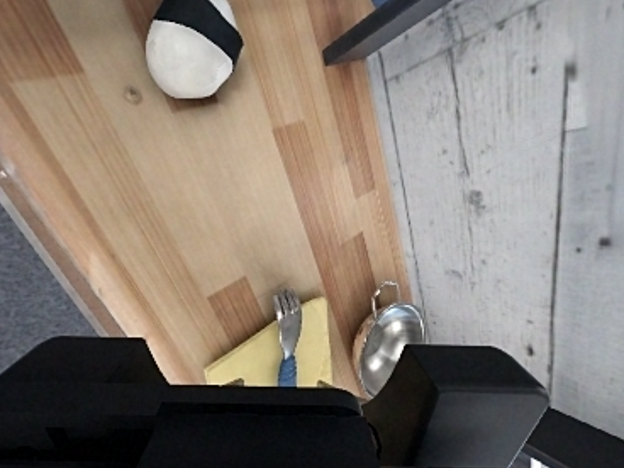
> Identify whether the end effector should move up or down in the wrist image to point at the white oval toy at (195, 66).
Up
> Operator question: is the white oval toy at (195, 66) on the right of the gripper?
No
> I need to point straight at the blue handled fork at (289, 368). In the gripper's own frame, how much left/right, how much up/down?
Right 0.5 centimeters and down 2.5 centimeters
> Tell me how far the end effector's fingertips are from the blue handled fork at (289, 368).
4.3 centimeters
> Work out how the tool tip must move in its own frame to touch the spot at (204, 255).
Left 5.0 centimeters, up 6.4 centimeters and forward 4.6 centimeters
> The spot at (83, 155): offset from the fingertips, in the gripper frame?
Left 9.8 centimeters, up 12.4 centimeters and forward 3.1 centimeters
